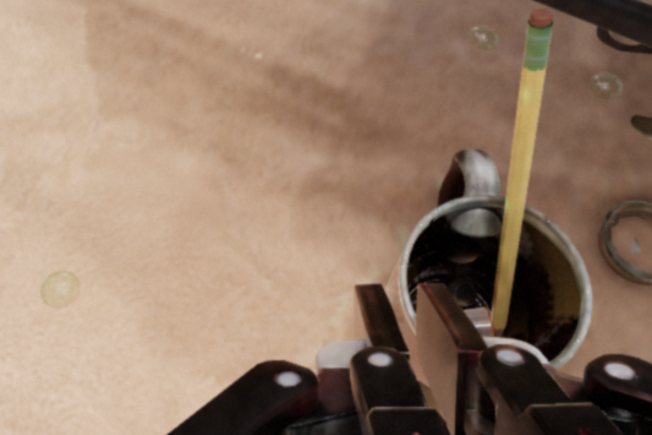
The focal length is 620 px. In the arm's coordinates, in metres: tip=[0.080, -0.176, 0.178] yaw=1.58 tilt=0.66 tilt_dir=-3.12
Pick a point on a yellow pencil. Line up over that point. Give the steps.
Yellow pencil: pixel (504, 283)
Spot straight below the gripper: (345, 390)
Error right in the image ≈ 0.068 m
Error up in the image ≈ 0.037 m
Image right, in the arm's axes = (cos(yaw), sin(yaw)) = (cos(1.58), sin(1.58)) = (-0.009, 1.000)
Image up, in the arm's axes = (-sin(yaw), cos(yaw)) = (-1.000, -0.009)
Move = error right × image right + error up × image up = 0.068 × (-0.009, 1.000) + 0.037 × (-1.000, -0.009) = (-0.038, 0.068) m
Target = tip + move = (0.080, -0.176) + (-0.038, 0.068) = (0.042, -0.108) m
Length of the move = √((-0.038)² + 0.068²) = 0.078 m
Lined up already (within 0.02 m)? 0.078 ≥ 0.02, so no
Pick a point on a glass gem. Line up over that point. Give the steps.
Glass gem: pixel (67, 284)
Spot straight below the gripper: (345, 390)
Error right in the image ≈ -0.142 m
Error up in the image ≈ 0.055 m
Image right, in the arm's axes = (cos(yaw), sin(yaw)) = (cos(1.58), sin(1.58)) = (-0.009, 1.000)
Image up, in the arm's axes = (-sin(yaw), cos(yaw)) = (-1.000, -0.009)
Move = error right × image right + error up × image up = -0.142 × (-0.009, 1.000) + 0.055 × (-1.000, -0.009) = (-0.054, -0.142) m
Target = tip + move = (0.080, -0.176) + (-0.054, -0.142) = (0.026, -0.318) m
Length of the move = √((-0.054)² + (-0.142)²) = 0.152 m
Lined up already (within 0.02 m)? 0.152 ≥ 0.02, so no
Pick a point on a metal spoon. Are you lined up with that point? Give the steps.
Metal spoon: pixel (646, 125)
Spot straight below the gripper: (345, 390)
Error right in the image ≈ 0.187 m
Error up in the image ≈ 0.142 m
Image right, in the arm's axes = (cos(yaw), sin(yaw)) = (cos(1.58), sin(1.58)) = (-0.009, 1.000)
Image up, in the arm's axes = (-sin(yaw), cos(yaw)) = (-1.000, -0.009)
Move = error right × image right + error up × image up = 0.187 × (-0.009, 1.000) + 0.142 × (-1.000, -0.009) = (-0.144, 0.186) m
Target = tip + move = (0.080, -0.176) + (-0.144, 0.186) = (-0.064, 0.010) m
Length of the move = √((-0.144)² + 0.186²) = 0.235 m
Lined up (within 0.02 m)? 0.235 ≥ 0.02, so no
